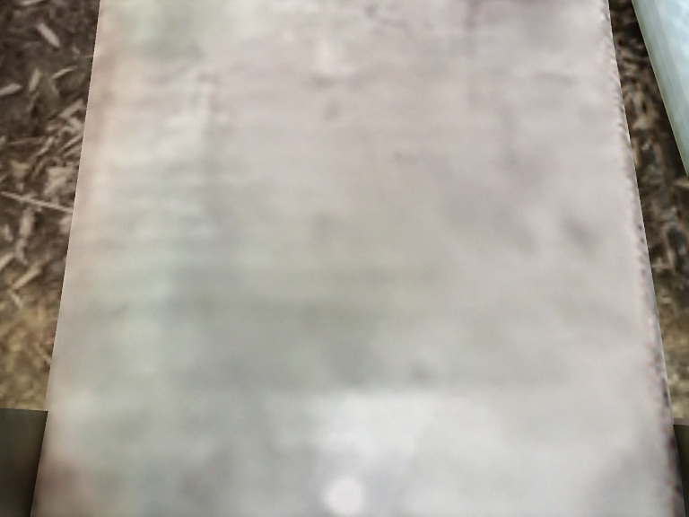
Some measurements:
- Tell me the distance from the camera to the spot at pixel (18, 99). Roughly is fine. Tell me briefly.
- Somewhere near 25 cm.
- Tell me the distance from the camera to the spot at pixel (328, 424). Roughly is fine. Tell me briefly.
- Somewhere near 7 cm.
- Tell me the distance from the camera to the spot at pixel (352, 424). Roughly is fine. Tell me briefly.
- Somewhere near 7 cm.
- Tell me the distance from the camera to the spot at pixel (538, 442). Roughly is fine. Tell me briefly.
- Somewhere near 7 cm.
